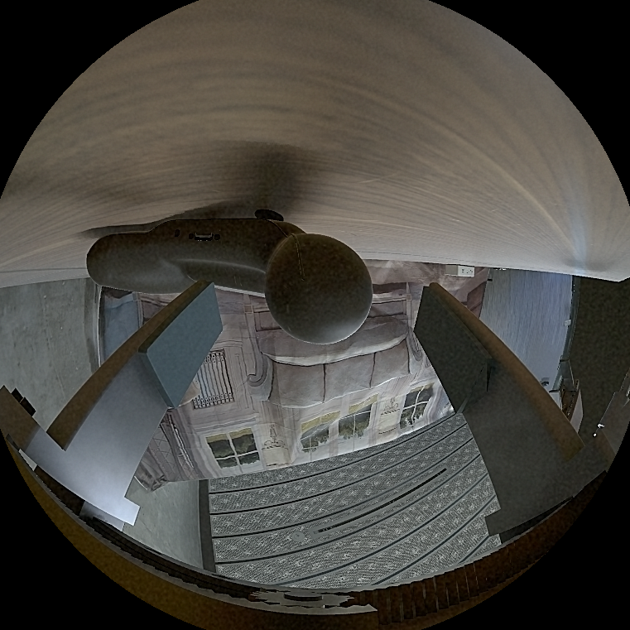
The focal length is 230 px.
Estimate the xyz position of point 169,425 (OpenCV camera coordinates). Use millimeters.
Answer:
(-505, 384, 624)

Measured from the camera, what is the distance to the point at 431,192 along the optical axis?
80 millimetres

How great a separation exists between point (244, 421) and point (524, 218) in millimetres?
848

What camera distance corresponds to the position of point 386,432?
961 mm

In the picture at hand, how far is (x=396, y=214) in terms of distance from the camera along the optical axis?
126 mm

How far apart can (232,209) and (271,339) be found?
0.55m

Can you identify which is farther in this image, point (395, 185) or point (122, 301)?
point (122, 301)

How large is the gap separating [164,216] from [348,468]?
77.38 inches

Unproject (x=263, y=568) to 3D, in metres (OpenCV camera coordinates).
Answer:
(-0.282, 1.412, 0.692)

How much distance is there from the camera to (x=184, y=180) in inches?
2.40

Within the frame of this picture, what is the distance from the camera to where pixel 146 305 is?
554mm

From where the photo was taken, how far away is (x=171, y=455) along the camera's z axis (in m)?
0.64

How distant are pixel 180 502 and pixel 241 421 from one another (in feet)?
2.77

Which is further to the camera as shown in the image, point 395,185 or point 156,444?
point 156,444

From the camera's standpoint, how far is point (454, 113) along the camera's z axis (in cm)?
2.8

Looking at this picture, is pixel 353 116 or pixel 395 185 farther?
pixel 395 185

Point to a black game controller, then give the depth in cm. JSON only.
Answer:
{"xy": [313, 272], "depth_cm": 5.3}

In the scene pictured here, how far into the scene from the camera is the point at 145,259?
4.07 inches
